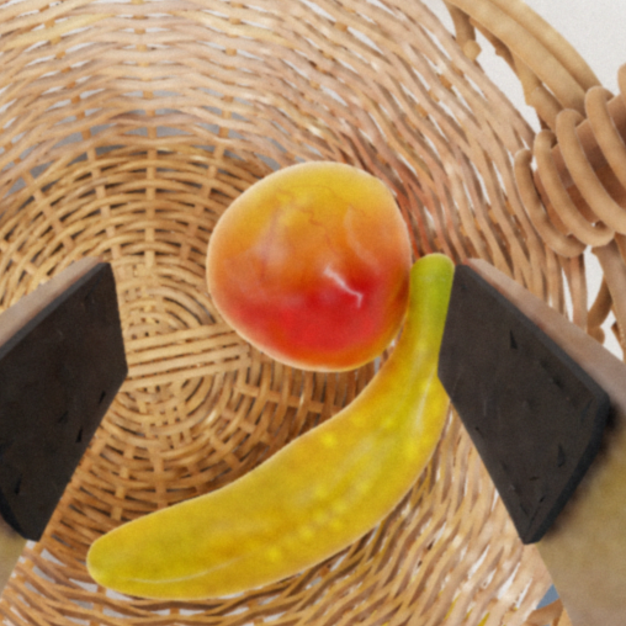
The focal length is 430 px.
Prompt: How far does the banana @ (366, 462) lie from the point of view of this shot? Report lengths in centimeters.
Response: 10.5 centimeters

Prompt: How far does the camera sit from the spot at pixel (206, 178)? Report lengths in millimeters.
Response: 145 millimeters

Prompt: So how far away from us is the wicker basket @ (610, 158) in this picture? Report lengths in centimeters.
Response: 4.5 centimeters

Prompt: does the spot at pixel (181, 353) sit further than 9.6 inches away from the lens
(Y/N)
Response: N

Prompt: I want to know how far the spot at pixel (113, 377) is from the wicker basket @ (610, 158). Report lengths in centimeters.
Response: 8.7 centimeters

